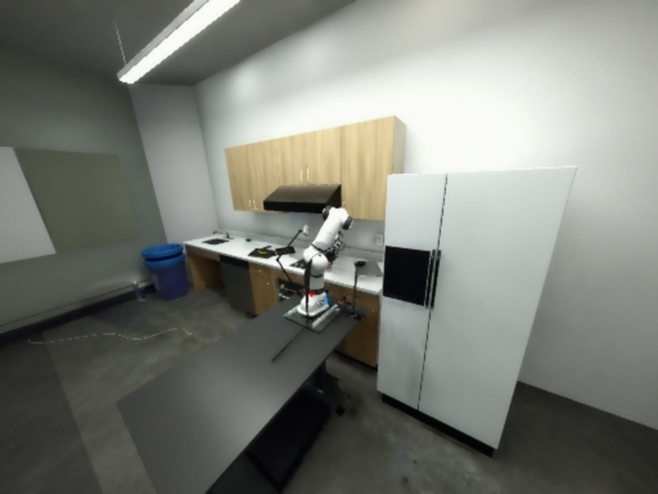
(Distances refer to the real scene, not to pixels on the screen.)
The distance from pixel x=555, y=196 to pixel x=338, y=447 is 1.85 metres.
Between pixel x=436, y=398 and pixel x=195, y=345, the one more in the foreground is pixel x=436, y=398.
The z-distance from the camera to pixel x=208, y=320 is 2.77 metres.
